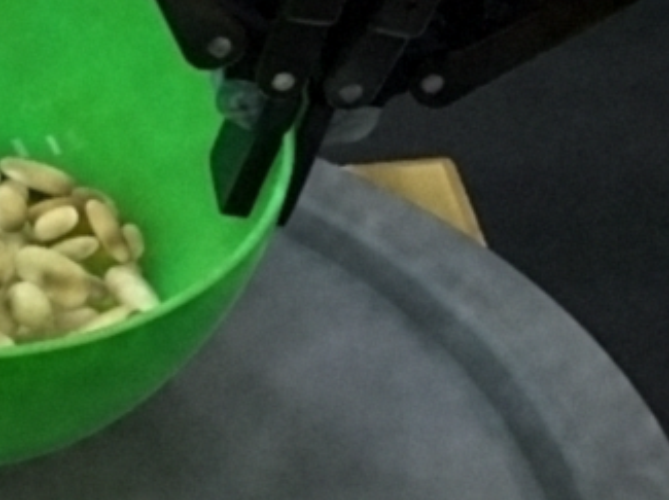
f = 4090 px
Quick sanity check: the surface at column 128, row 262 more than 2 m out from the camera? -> no
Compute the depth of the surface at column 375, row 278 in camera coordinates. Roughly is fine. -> about 1.01 m
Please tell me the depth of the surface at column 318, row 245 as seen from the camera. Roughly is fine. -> about 1.02 m
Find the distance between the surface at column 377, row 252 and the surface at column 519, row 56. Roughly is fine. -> about 0.10 m
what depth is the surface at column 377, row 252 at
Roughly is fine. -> about 1.01 m
